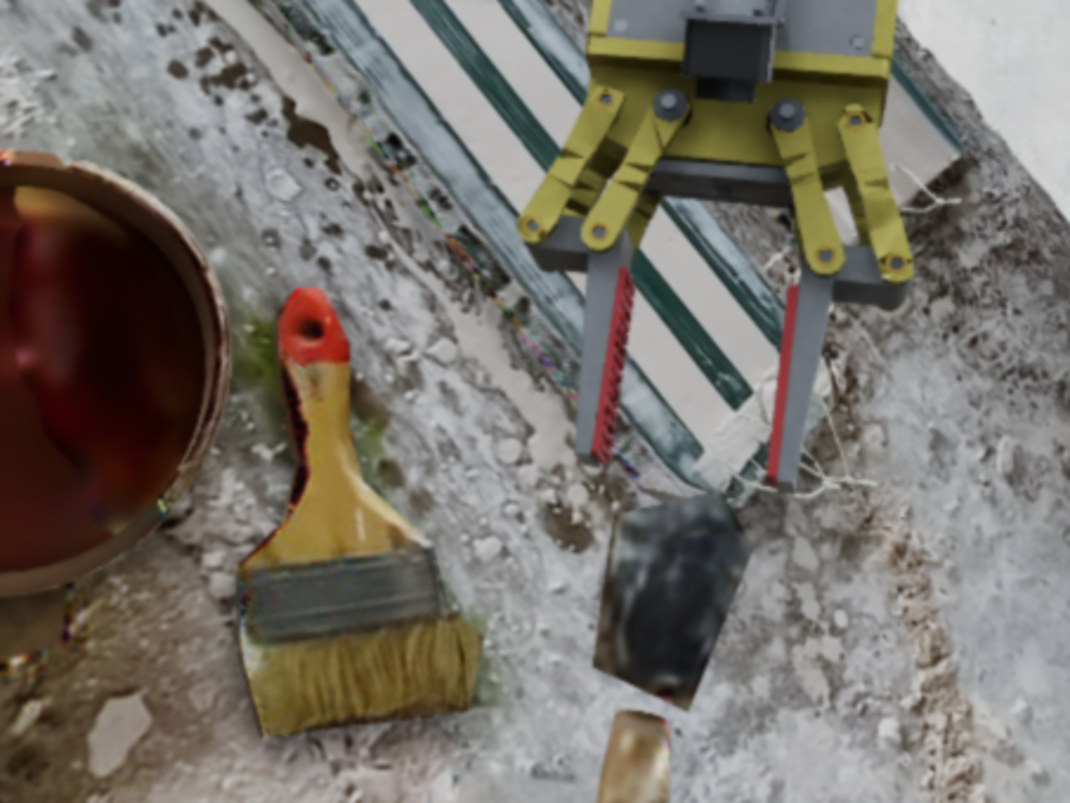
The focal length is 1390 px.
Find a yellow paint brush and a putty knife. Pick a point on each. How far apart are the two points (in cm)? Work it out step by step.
Yellow paint brush: at (369, 589), depth ~ 64.2 cm
Putty knife: at (650, 601), depth ~ 45.1 cm
Gap in the image plane ~ 12.3 cm
Depth gap = 64.2 - 45.1 = 19.1 cm
Straight-line distance = sqrt(gap in the image plane**2 + depth gap**2) = sqrt(12.3**2 + 19.1**2) = 22.7 cm
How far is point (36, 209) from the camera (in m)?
0.645
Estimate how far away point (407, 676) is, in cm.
63.1
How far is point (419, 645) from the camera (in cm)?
63.8
